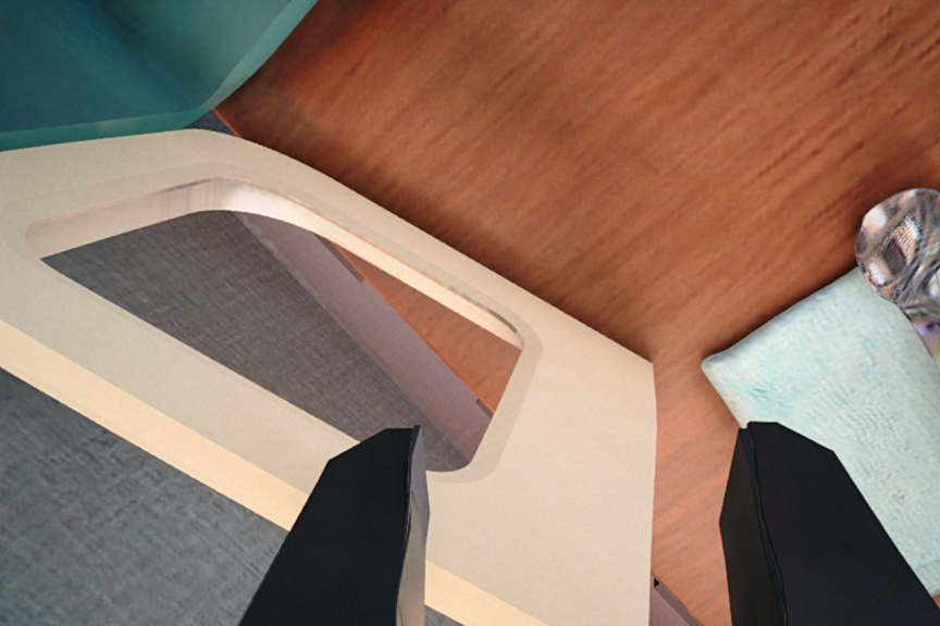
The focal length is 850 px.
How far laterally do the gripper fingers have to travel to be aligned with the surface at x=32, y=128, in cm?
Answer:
Just about 12.3 cm to the left.
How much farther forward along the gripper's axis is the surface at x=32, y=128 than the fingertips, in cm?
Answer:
The surface at x=32, y=128 is 10.2 cm ahead.
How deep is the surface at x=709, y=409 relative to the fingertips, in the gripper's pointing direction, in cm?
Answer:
That'd be 12.4 cm.
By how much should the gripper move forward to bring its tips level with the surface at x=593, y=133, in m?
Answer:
0.169 m along the approach axis.
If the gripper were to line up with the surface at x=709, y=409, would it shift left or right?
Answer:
It's right for the surface at x=709, y=409.
